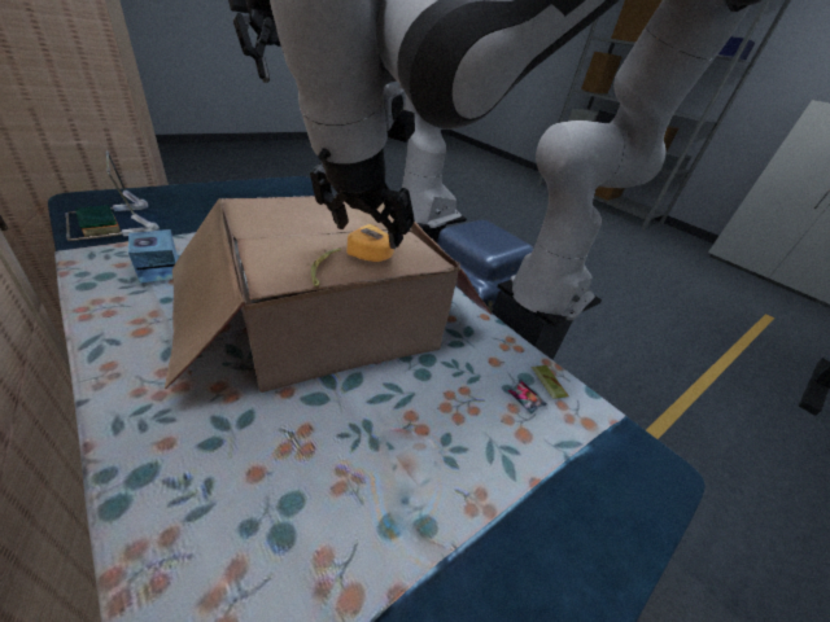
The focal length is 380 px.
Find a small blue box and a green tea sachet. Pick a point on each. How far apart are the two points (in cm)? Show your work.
Small blue box: at (144, 250), depth ≈ 71.5 cm
Green tea sachet: at (538, 369), depth ≈ 70.3 cm
Gap in the image plane ≈ 77.2 cm
Depth gap = 71.5 - 70.3 = 1.2 cm
Straight-line distance = √(gap in the image plane² + depth gap²) = √(77.2² + 1.2²) = 77.2 cm
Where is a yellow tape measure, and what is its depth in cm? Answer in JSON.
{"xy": [370, 245], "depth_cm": 56.6}
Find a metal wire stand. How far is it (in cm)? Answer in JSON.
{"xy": [144, 205], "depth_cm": 97.9}
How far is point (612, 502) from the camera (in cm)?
52.3
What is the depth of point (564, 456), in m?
0.567
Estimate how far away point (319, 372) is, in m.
0.612
